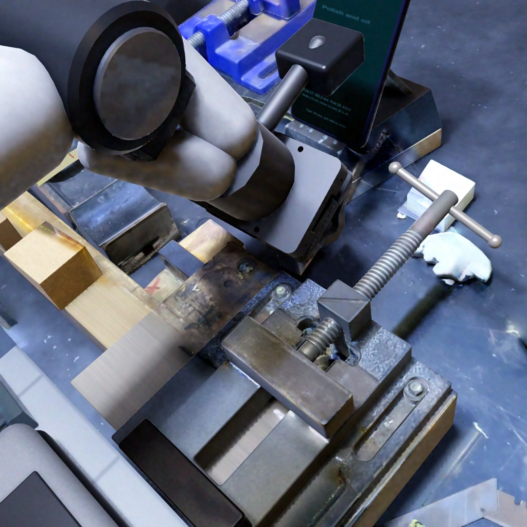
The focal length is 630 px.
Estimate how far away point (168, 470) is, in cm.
32.0
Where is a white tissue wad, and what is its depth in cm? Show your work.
Position in the image: (462, 262)
Edges: (442, 276), (470, 241)
Span in the image = sqrt((470 - 442)^2 + (276 - 241)^2) = 45 px
Actual span ≈ 3.5 cm
Distance = focal length * actual span / span in the image = 630 * 3.5 / 45 = 49.0 cm
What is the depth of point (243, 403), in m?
0.358
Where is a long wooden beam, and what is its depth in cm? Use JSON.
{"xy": [48, 265], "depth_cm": 43.5}
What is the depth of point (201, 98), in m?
0.330
